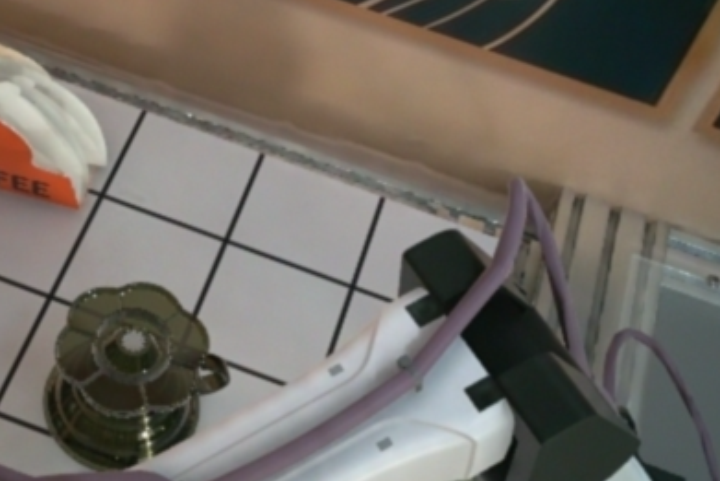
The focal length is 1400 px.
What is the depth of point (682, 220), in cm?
111.4
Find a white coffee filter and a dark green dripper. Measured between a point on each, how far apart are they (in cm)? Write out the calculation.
White coffee filter: at (83, 126), depth: about 103.2 cm
Dark green dripper: at (146, 417), depth: about 90.2 cm
Gap across the image: about 20.3 cm
Depth gap = 103.2 - 90.2 = 13.0 cm
Distance = sqrt(gap across the image^2 + depth gap^2) = sqrt(20.3^2 + 13.0^2) = 24.1 cm
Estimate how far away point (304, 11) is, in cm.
107.9
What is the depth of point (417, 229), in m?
1.08
